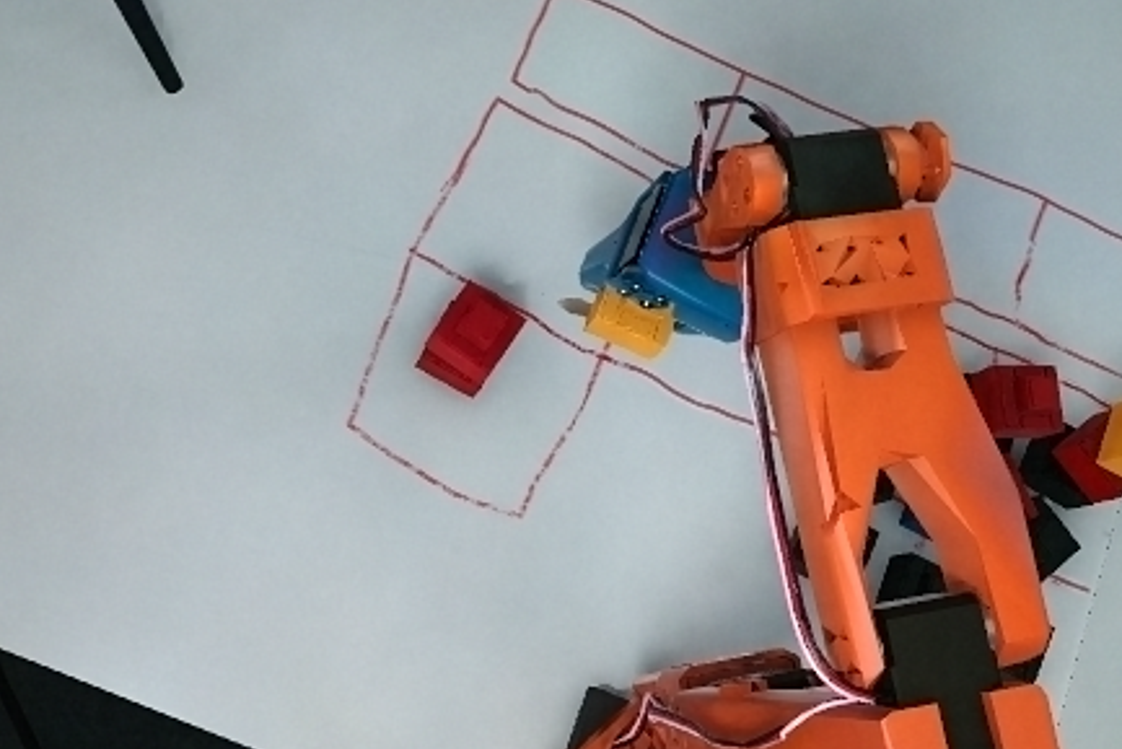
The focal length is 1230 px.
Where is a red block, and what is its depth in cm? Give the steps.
Location: (1035, 403)
Edge pixels: (1018, 366), (1018, 437)
Span in pixels = 437 − 366 = 71 px
True span ≈ 3.4 cm
Distance = focal length × true span / span in pixels = 1230 × 3.4 / 71 = 58.9 cm
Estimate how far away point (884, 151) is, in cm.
35.7
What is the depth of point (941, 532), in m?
0.358
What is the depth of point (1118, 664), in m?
0.616
